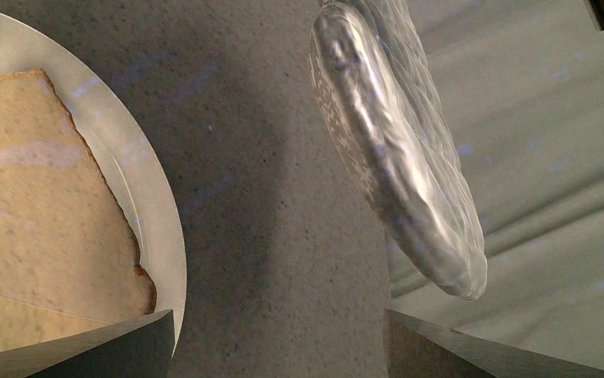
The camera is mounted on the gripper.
How far is the silver oven mitt near (381, 93) located from the surface at (580, 239)? Answer in a sentence.

The direct distance between the silver oven mitt near (381, 93) and the surface at (580, 239) works out to 402 mm.

Which sits further from the lens, the silver oven mitt near (381, 93) or the surface at (23, 22)? Answer in a sentence.

Looking at the surface at (23, 22) and the silver oven mitt near (381, 93), the one further back is the surface at (23, 22).

Please report the distance between the lens and the surface at (317, 56). Answer in a sentence.

As far as I can tell, the surface at (317, 56) is 182 mm from the camera.

Depth to the surface at (466, 110), please. Answer in a sentence.

As far as I can tell, the surface at (466, 110) is 641 mm from the camera.

Any idea how far the surface at (138, 75) is from the surface at (317, 56)? Answer in a sentence.

The distance of the surface at (138, 75) from the surface at (317, 56) is about 220 mm.

From this vantage point, how far off is the surface at (217, 179)? Answer in a sentence.

Looking through the camera, the surface at (217, 179) is about 408 mm away.

What distance separates the surface at (466, 110) from the surface at (217, 179)? Answer in a sentence.

Measured in 3D, the distance from the surface at (466, 110) to the surface at (217, 179) is 328 mm.

